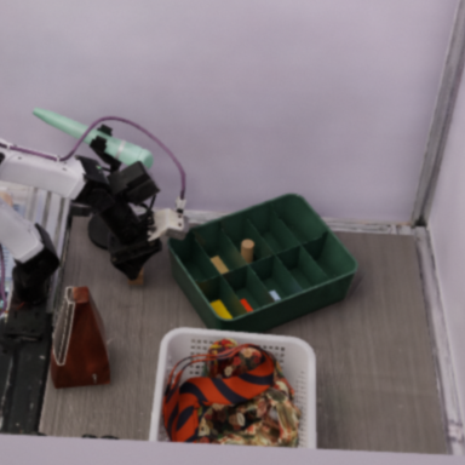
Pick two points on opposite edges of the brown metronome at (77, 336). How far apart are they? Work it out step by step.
Real span ≈ 9.2 cm
Endpoints: (53, 338), (106, 334)
Span in the image = √((106 − 53)² + (338 − 334)²) = 53 px
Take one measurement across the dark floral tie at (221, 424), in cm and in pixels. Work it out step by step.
Real span ≈ 7.6 cm
Endpoints: (201, 422), (245, 428)
Span in the image = √((245 − 201)² + (428 − 422)²) = 44 px
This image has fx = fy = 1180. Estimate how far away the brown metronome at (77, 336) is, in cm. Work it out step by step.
Depth = focal length × real span ÷ span in the image = 1180 × 9.2 ÷ 53 = 204.8 cm
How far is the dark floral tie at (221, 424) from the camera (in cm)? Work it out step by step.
Depth = focal length × real span ÷ span in the image = 1180 × 7.6 ÷ 44 = 203.8 cm
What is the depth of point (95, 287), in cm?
226.8
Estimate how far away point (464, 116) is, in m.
2.173
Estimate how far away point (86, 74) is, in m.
2.287
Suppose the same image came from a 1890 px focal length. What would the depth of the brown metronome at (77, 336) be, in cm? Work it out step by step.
Depth = focal length × real span ÷ span in the image = 1890 × 9.2 ÷ 53 = 328.1 cm
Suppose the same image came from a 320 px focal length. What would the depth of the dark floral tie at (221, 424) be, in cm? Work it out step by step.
Depth = focal length × real span ÷ span in the image = 320 × 7.6 ÷ 44 = 55.3 cm
